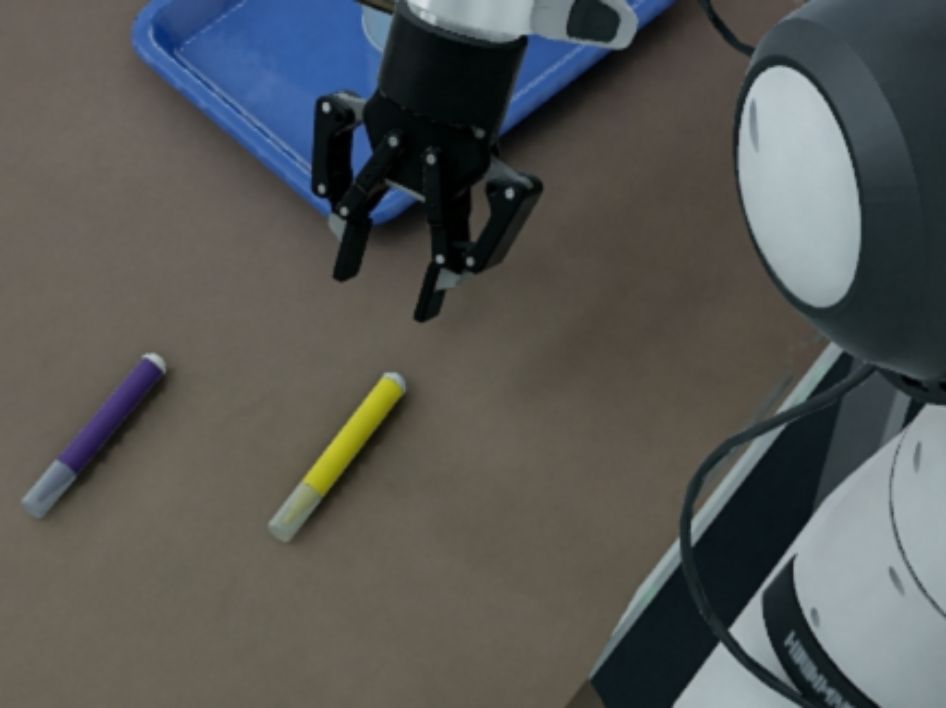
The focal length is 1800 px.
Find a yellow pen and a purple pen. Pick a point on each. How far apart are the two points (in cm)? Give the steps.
Yellow pen: pixel (356, 430), depth ~ 110.3 cm
Purple pen: pixel (136, 388), depth ~ 113.4 cm
Gap in the image plane ~ 14.1 cm
Depth gap = 113.4 - 110.3 = 3.1 cm
Distance = sqrt(gap in the image plane**2 + depth gap**2) = sqrt(14.1**2 + 3.1**2) = 14.4 cm
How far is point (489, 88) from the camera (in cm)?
96.3
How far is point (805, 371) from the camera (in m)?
1.11
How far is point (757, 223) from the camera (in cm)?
51.0
